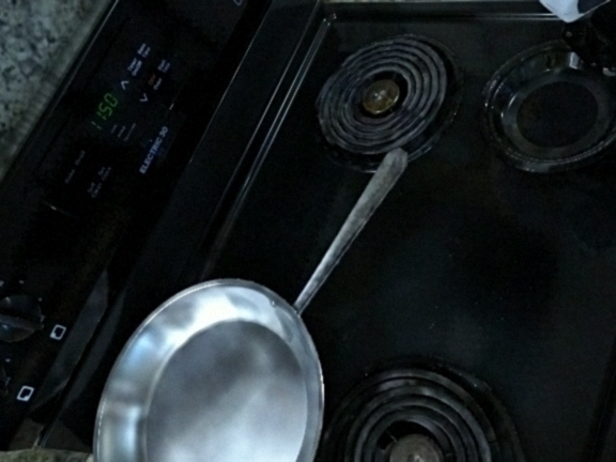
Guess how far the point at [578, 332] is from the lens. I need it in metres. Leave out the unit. 0.529
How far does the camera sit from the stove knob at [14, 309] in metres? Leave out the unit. 0.589
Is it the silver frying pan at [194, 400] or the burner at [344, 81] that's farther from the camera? burner
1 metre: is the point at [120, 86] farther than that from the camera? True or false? false
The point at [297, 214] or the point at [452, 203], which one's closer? point at [452, 203]
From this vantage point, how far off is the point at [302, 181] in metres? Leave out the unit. 0.777
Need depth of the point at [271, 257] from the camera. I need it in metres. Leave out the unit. 0.748
